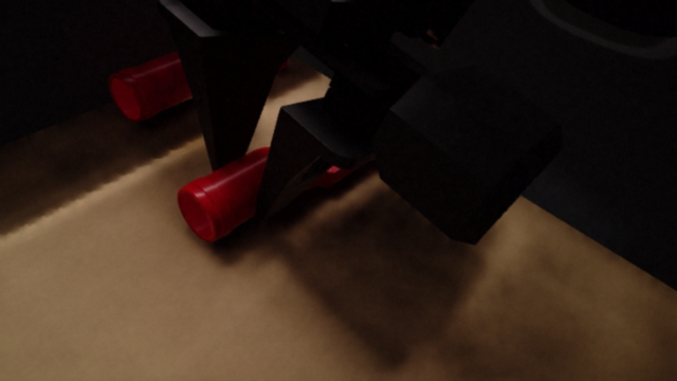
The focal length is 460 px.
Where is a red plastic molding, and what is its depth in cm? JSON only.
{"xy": [203, 203], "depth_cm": 18.1}
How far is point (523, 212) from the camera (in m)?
0.252
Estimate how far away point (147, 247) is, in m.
0.192
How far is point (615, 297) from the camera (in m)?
0.222
